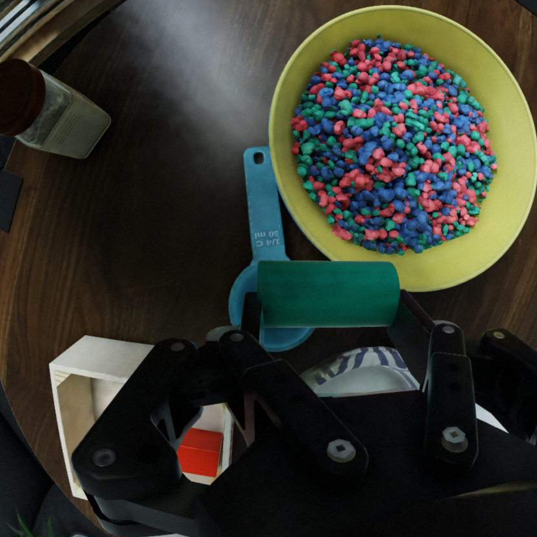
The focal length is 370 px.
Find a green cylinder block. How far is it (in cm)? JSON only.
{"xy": [351, 296], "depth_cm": 14.9}
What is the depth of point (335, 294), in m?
0.15
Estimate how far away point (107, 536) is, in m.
0.91
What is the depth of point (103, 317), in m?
0.28
